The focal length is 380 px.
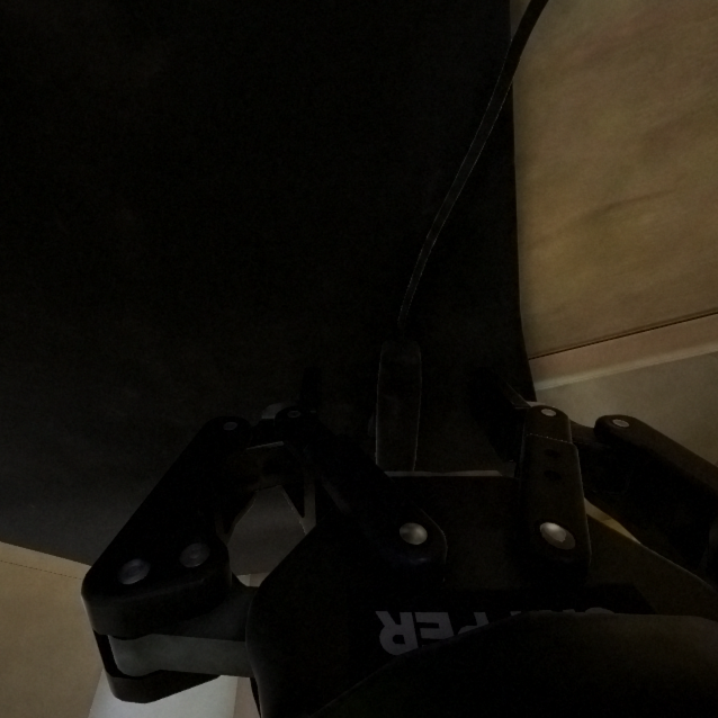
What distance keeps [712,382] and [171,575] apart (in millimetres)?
216

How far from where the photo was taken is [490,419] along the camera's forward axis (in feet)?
0.490

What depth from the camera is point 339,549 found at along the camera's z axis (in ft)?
0.244

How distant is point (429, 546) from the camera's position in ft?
0.223

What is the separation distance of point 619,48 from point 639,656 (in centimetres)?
12.3

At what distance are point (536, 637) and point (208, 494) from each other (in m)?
0.073

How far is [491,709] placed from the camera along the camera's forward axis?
33 mm

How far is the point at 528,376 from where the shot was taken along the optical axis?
16.8 centimetres

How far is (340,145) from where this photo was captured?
10.4 centimetres

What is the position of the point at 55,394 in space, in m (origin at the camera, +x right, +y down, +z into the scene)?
(-0.151, 0.017, 0.181)

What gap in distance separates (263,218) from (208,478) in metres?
0.079

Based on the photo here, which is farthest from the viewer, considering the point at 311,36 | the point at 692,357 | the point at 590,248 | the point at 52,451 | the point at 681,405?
the point at 52,451

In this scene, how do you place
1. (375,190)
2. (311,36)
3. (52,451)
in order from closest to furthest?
1. (311,36)
2. (375,190)
3. (52,451)

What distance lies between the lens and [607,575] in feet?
0.238

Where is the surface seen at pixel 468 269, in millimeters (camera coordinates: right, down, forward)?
(38, -32, 138)

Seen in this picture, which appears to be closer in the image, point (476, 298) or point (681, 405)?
point (476, 298)

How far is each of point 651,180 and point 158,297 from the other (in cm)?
16.9

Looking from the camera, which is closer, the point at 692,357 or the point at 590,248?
the point at 590,248

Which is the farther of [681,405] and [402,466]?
[681,405]

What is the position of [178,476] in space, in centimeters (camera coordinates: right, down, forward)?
(-4.3, 2.8, 8.8)

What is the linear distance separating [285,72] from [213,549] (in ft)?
0.352

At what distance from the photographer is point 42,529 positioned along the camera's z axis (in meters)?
0.277

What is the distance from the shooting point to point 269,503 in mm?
233
